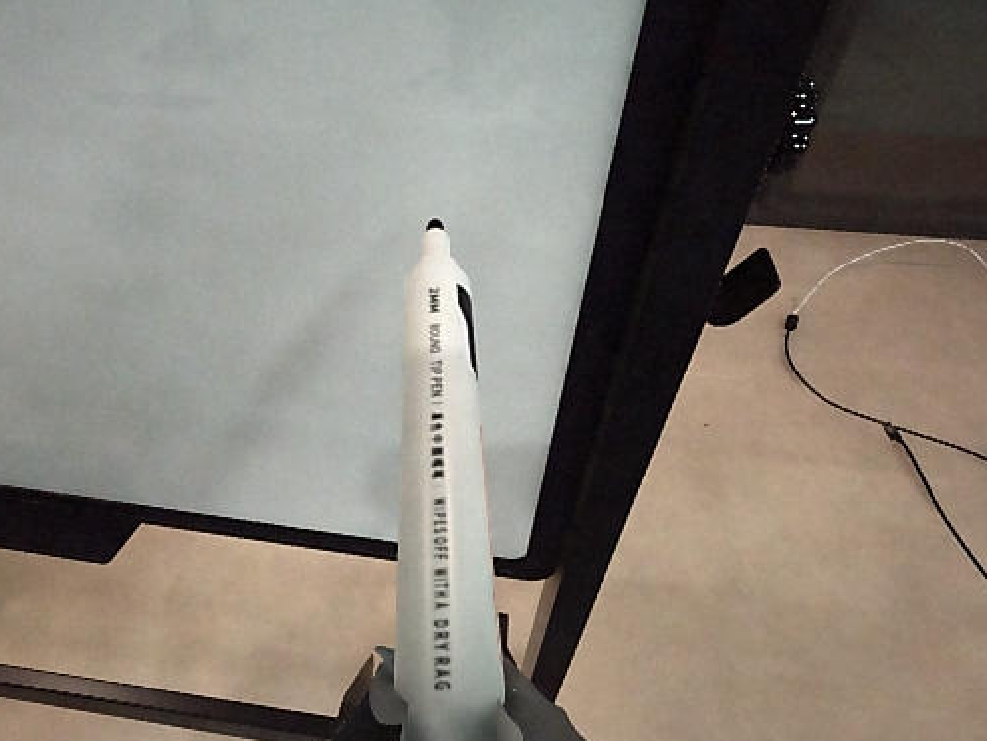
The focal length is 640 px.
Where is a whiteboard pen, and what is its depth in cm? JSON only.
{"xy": [435, 466], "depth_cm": 10.4}
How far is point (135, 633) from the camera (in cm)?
101.6
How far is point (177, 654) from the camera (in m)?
0.990
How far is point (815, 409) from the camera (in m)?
1.360
